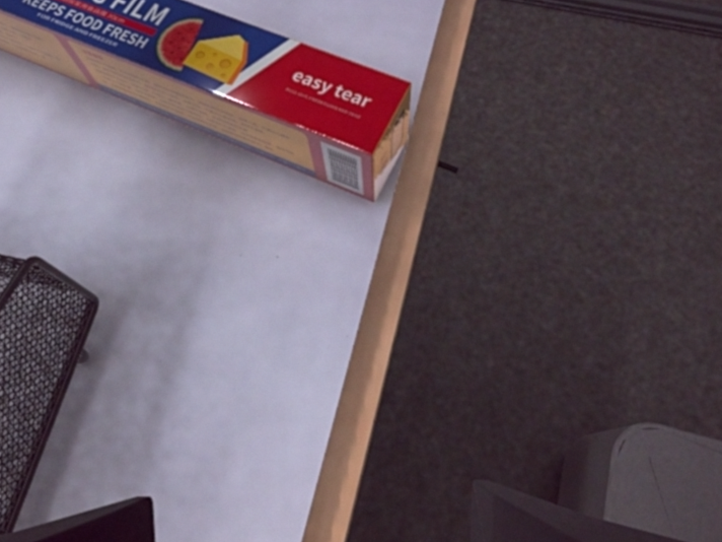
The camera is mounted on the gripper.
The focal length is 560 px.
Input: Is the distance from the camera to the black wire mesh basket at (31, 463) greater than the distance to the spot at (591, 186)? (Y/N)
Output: N
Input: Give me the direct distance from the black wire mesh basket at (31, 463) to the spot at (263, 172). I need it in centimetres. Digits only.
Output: 19.7
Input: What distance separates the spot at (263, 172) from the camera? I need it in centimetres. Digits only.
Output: 34.6
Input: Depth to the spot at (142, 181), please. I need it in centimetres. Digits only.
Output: 34.7
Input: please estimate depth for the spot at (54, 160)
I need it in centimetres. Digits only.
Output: 35.5
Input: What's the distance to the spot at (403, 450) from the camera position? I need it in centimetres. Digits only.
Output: 90.5
